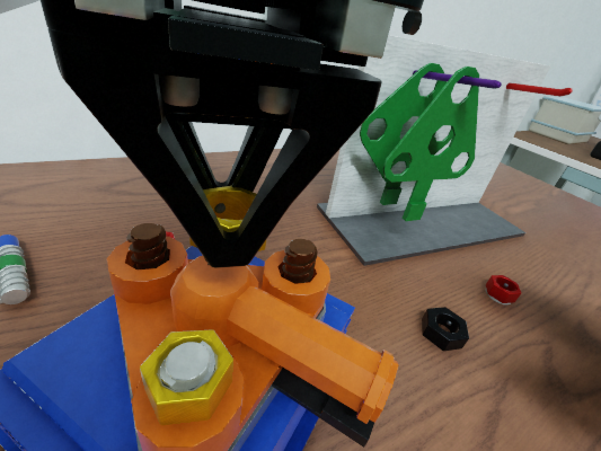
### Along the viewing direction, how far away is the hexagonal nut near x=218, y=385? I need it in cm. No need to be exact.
12 centimetres

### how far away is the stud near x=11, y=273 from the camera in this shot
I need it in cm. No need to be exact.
27 centimetres

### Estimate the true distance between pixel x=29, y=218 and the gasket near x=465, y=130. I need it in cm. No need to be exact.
49 centimetres

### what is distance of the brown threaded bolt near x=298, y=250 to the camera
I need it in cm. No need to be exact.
18 centimetres

